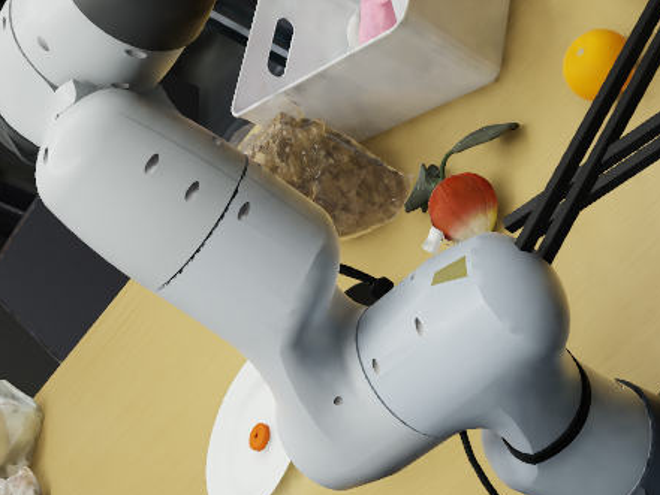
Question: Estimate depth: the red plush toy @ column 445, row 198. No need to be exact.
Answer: 1.2 m.

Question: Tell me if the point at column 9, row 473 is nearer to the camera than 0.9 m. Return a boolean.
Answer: False

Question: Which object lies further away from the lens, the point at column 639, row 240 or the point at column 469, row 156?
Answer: The point at column 469, row 156.

